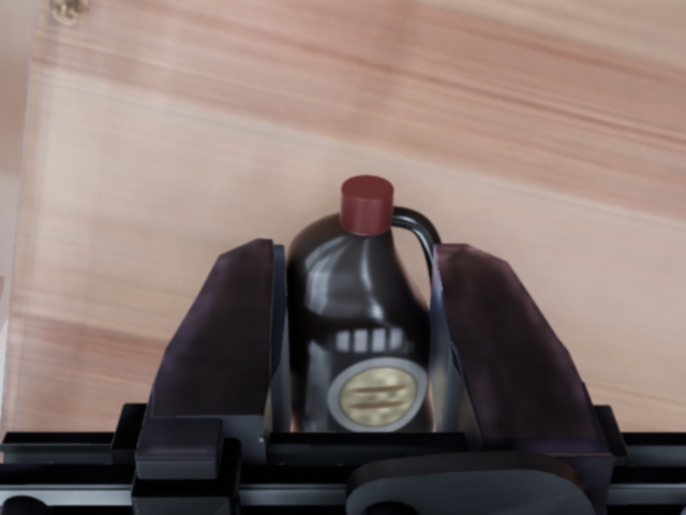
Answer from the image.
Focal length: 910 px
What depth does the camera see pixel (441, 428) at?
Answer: 14.3 cm
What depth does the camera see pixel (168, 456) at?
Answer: 11.2 cm
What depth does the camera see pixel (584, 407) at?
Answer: 11.8 cm
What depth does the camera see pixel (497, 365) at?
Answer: 12.5 cm
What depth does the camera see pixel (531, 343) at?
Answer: 12.9 cm
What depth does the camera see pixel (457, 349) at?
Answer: 12.8 cm
